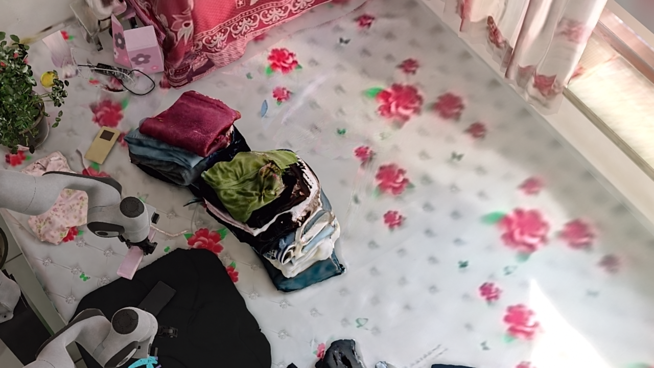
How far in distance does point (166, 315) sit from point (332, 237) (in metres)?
0.618

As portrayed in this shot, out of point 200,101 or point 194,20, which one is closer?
point 200,101

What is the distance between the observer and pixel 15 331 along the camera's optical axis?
2.918 m

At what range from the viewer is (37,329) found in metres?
2.998

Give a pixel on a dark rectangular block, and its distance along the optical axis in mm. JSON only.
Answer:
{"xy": [153, 304], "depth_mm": 2814}

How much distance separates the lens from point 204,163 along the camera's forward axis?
291.4 centimetres

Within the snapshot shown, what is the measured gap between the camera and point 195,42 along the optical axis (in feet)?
10.481

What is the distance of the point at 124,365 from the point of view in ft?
8.912

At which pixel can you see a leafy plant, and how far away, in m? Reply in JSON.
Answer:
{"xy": [24, 126], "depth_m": 3.066}

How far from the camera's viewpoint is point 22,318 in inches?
113.60

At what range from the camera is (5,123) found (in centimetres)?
295.6

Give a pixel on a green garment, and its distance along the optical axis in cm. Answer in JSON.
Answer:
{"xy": [232, 188], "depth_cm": 279.6}

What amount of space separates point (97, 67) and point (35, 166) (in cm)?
51.2

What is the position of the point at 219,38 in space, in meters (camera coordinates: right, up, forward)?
(-0.417, 0.566, 3.259)

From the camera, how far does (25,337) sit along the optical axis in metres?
2.989

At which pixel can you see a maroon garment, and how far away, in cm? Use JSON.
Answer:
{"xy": [204, 115], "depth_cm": 290.4}

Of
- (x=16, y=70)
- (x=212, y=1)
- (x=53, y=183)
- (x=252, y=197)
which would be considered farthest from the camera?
(x=212, y=1)

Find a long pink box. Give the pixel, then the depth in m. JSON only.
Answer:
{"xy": [137, 254], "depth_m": 2.761}

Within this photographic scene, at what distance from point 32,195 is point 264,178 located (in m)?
0.750

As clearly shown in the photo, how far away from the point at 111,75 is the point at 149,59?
0.182m

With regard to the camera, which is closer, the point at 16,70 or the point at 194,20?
the point at 16,70

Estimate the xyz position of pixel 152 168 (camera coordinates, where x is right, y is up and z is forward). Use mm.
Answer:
(-643, 56, 3096)
